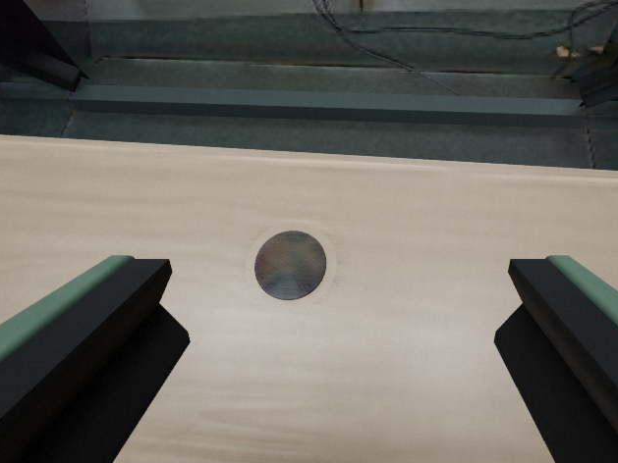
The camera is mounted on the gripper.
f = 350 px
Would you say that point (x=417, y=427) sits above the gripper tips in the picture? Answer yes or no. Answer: No.
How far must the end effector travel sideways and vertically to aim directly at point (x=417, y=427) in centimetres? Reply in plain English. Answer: I'd say 3.6 centimetres to the right and 13.3 centimetres down.
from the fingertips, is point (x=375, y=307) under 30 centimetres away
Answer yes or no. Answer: Yes.
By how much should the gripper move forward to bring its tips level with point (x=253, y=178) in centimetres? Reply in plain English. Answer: Approximately 17.4 centimetres.
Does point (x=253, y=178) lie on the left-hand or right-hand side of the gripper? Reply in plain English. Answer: Left, that's it.
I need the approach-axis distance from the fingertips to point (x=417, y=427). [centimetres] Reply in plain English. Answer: Roughly 6.0 centimetres.
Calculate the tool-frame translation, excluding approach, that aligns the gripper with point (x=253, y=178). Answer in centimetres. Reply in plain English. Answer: Aligning the claw with point (x=253, y=178) in gripper coordinates takes 7.2 centimetres to the left and 2.2 centimetres down.
